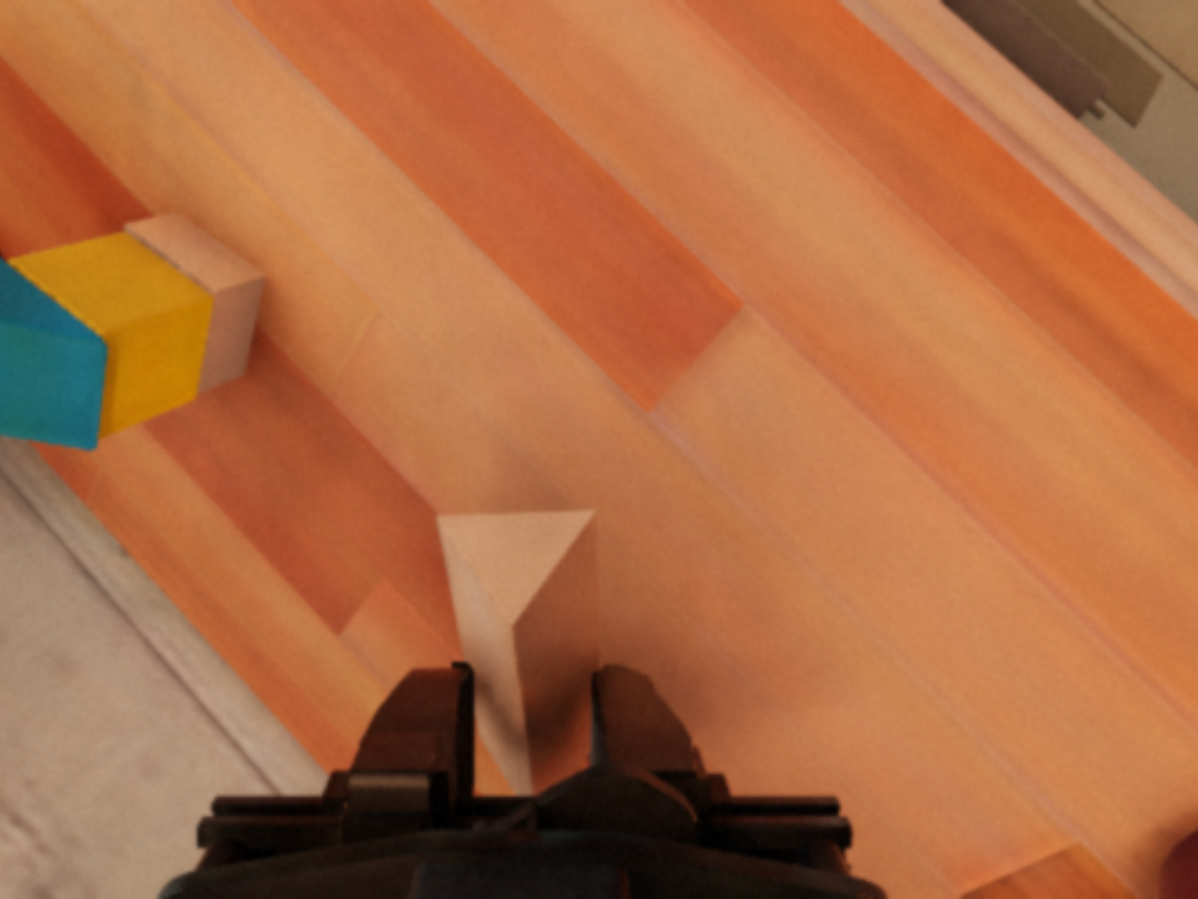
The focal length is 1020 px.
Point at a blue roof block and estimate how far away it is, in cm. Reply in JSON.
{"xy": [8, 348], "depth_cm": 19.5}
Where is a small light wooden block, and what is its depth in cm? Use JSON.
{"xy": [243, 295], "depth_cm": 23.1}
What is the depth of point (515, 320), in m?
0.20
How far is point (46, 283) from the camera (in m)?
0.20
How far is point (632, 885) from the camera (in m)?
0.14
